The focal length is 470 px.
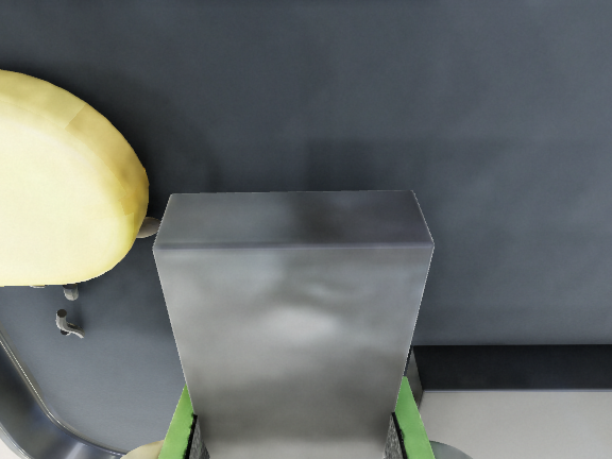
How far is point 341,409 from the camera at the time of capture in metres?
0.13

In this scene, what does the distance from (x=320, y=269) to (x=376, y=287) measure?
0.044 feet

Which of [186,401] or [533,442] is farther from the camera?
[533,442]

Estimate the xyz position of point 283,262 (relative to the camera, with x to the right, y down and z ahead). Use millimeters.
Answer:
(-5, 7, 96)

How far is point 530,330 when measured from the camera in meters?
0.18

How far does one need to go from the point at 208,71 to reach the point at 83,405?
171 millimetres

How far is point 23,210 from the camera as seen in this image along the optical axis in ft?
0.39

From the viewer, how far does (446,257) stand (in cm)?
15.7

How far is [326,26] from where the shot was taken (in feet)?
0.36

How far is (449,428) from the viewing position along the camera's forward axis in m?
0.18

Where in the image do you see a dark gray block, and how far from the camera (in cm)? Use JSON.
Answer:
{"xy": [319, 376], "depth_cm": 12.1}

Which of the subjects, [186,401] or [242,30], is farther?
[186,401]

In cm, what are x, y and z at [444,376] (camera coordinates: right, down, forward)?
(5.1, 5.4, 17.3)

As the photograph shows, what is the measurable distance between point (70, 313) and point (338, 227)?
4.87 inches

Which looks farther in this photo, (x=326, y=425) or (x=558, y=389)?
(x=558, y=389)

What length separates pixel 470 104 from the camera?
0.12m

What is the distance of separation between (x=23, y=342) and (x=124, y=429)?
2.81 inches

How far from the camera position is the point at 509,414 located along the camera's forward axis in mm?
179
